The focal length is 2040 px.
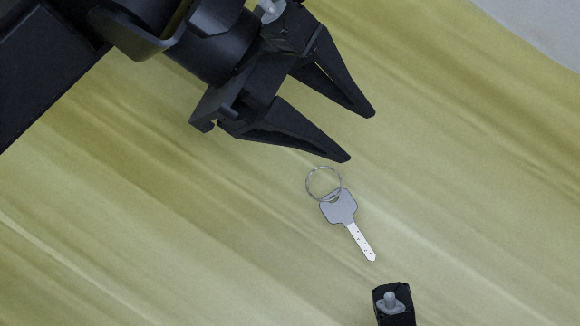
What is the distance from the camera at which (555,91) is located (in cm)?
156.0

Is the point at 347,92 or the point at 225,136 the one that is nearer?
the point at 347,92

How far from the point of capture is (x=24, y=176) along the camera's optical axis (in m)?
1.548

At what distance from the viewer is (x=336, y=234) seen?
153.6 cm

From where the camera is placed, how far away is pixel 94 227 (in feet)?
5.048

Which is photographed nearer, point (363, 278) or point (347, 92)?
point (347, 92)

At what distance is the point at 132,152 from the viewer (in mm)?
1552

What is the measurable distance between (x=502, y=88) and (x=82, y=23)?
0.359m

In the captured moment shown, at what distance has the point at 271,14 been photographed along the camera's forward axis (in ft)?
4.169

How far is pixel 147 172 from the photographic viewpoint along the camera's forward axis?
154.8 centimetres

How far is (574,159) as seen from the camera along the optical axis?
154.7cm

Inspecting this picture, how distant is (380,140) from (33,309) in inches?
11.47

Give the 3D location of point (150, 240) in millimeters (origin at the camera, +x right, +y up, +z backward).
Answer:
(-105, -58, -1536)

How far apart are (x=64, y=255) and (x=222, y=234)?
0.120 m

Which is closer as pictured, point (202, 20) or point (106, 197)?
point (202, 20)

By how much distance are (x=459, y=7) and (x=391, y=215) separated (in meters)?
0.173

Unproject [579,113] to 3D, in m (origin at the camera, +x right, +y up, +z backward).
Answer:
(0.221, 0.038, -1.556)

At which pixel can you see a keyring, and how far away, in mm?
[344,208], 1537 mm
